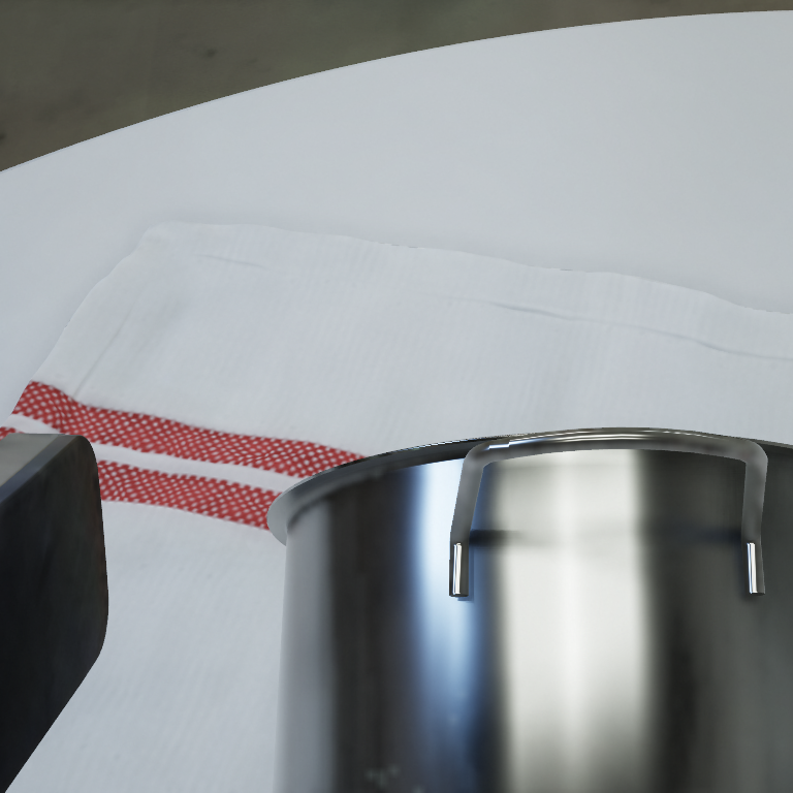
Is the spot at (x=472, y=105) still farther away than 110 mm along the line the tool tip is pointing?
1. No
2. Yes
2.
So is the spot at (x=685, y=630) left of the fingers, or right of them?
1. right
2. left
1.
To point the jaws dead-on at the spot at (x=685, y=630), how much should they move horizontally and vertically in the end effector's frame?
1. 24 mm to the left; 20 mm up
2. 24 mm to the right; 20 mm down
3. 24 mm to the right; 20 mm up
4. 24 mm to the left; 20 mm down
2.
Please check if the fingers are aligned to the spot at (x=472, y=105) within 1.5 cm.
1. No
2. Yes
1.
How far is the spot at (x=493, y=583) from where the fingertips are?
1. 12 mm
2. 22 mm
2.
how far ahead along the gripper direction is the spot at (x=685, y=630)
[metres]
0.011 m.
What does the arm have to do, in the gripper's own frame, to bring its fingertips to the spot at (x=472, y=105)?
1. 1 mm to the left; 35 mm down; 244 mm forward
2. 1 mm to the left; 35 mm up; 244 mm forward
2.
